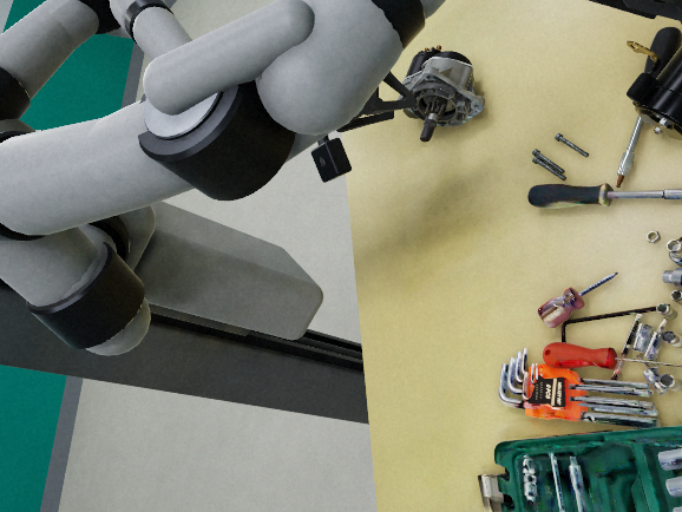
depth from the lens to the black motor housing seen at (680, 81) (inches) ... 20.7
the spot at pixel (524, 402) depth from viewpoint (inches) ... 23.5
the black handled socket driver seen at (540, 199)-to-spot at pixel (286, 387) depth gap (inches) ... 10.7
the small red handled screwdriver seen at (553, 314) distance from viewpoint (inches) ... 23.3
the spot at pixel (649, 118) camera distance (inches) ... 21.9
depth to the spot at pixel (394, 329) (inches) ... 30.7
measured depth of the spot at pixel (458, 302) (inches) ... 28.1
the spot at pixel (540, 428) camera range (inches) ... 23.2
